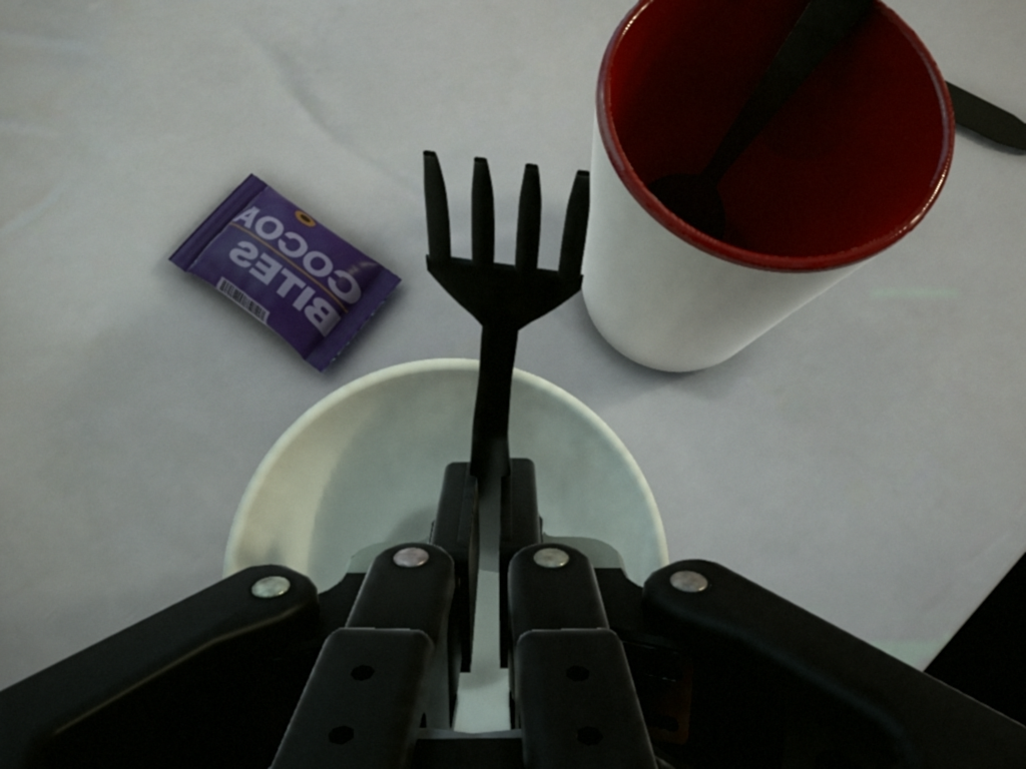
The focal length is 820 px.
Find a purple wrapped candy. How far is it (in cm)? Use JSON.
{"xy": [312, 291], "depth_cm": 27.5}
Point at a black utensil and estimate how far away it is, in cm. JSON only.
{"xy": [507, 307], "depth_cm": 12.0}
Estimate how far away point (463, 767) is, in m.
0.082
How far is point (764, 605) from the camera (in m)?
0.104
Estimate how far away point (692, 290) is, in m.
0.208
